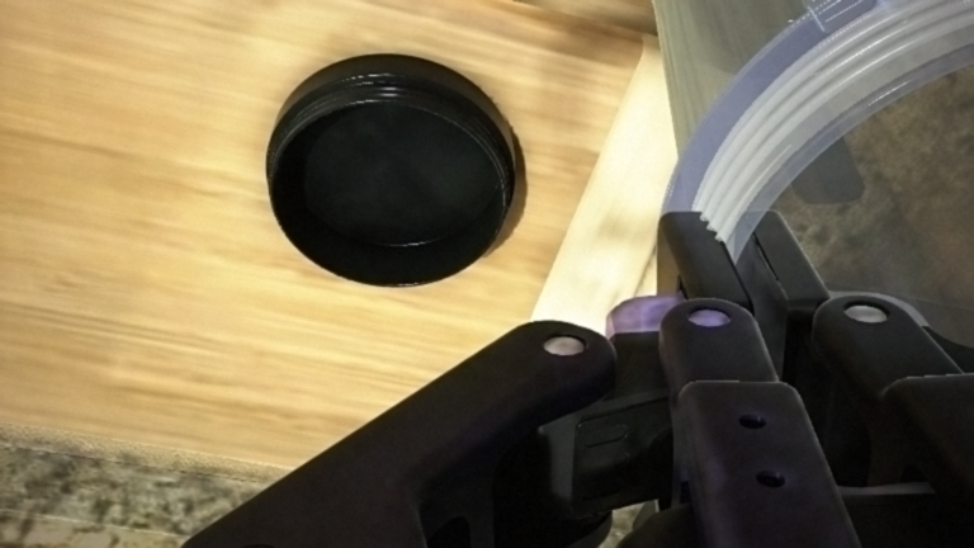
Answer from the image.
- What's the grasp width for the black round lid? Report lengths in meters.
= 0.093
